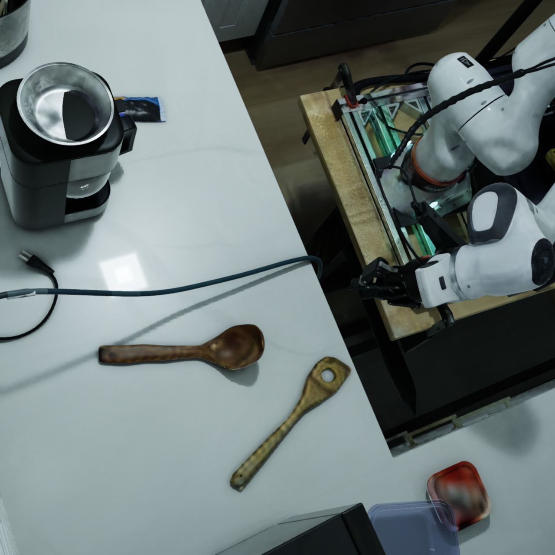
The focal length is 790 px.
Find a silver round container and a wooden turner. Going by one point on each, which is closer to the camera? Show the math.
Silver round container: pixel (48, 93), depth ≈ 116.0 cm
Wooden turner: pixel (340, 372), depth ≈ 141.9 cm
Compare the depths: 116.0 < 141.9
Closer to the camera: silver round container
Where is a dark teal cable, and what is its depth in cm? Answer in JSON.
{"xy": [24, 291], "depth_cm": 109.4}
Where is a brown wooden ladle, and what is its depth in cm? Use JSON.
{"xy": [244, 344], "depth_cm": 136.9}
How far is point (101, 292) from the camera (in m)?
1.186
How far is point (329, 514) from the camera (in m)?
1.052
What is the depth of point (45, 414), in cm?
125.7
